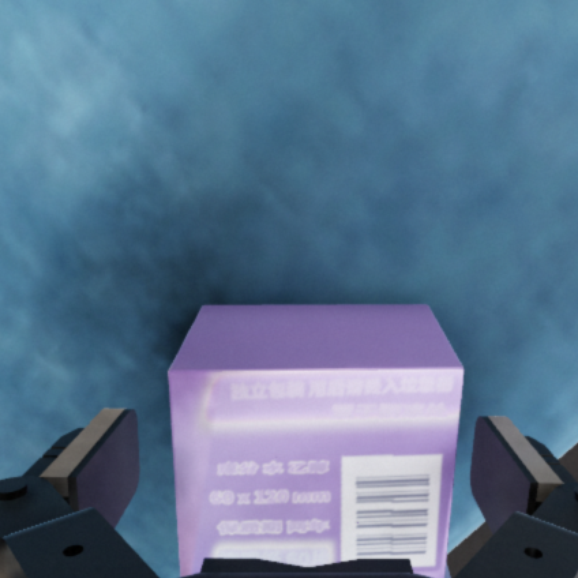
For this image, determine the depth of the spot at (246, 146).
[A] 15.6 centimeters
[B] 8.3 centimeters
A
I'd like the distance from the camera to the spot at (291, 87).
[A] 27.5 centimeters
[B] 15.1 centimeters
B
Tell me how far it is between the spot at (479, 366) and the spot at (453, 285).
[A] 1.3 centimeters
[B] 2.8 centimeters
B
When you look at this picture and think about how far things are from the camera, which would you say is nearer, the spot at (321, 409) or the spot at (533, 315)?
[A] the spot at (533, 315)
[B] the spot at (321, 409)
B
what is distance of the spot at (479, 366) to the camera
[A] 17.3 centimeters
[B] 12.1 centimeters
A
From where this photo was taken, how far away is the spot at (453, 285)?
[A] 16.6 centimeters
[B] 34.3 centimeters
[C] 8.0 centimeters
A
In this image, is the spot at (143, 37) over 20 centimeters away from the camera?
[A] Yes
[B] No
B
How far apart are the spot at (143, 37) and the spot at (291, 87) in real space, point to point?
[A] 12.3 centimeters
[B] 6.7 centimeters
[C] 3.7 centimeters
C
